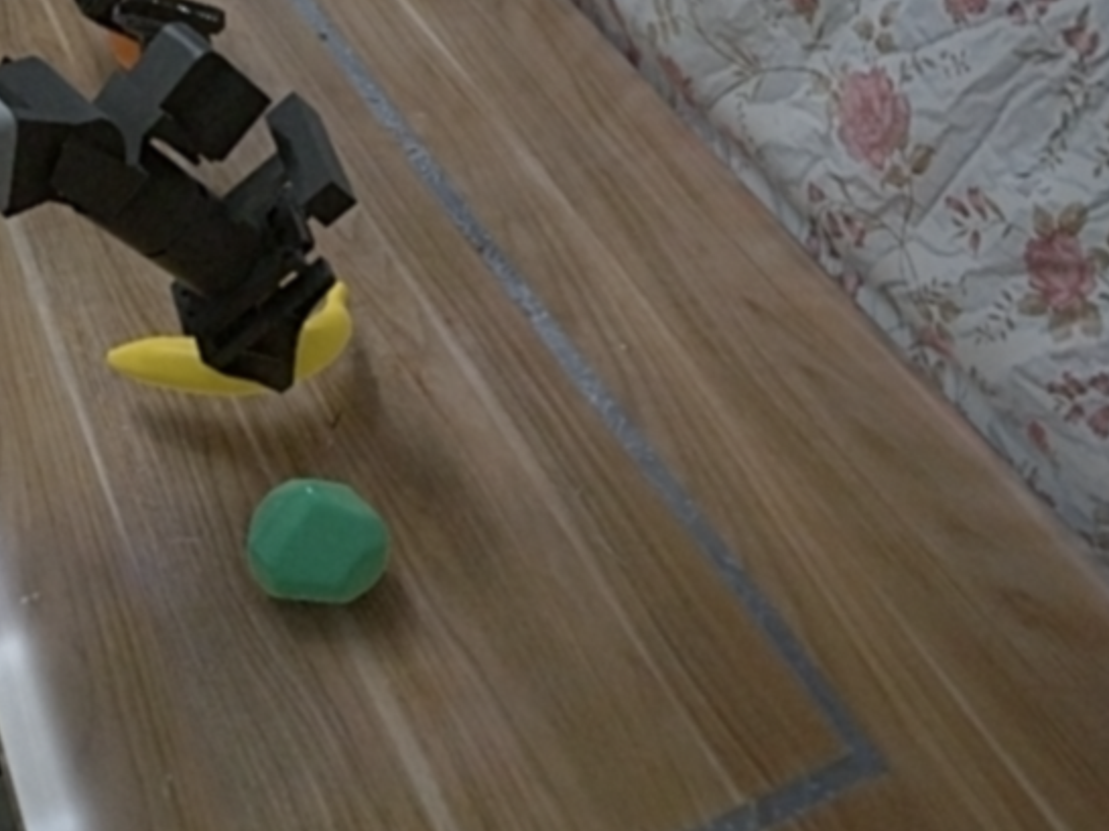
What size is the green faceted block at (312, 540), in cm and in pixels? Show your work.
True size ~ 8.5 cm
Edge pixels: (247, 540), (387, 540)
Apparent size = 387 - 247 = 140 px
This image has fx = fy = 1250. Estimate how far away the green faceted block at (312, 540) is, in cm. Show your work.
Depth = focal length * true size / apparent size = 1250 * 8.5 / 140 = 75.9 cm
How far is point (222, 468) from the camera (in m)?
0.872
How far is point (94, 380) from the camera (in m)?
0.914
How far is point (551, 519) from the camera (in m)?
0.870
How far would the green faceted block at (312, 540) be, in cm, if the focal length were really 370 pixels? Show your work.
Depth = focal length * true size / apparent size = 370 * 8.5 / 140 = 22.5 cm
